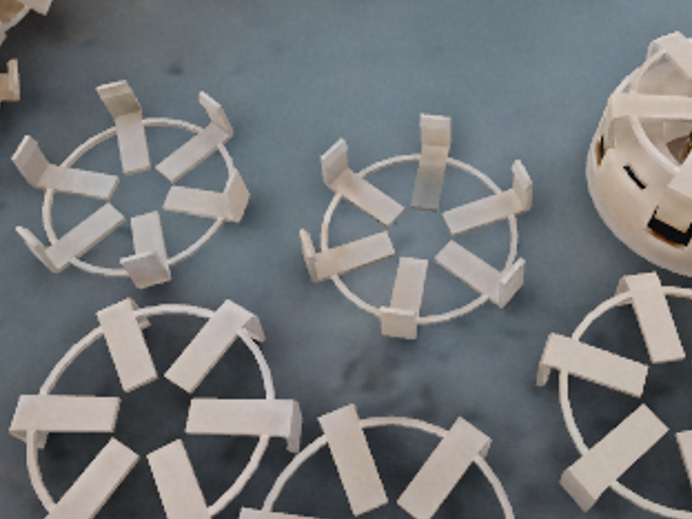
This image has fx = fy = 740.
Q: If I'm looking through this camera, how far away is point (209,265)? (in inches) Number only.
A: 8.2
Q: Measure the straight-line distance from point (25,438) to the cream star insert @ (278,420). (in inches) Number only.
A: 2.3
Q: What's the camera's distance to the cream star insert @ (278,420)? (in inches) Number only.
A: 6.6
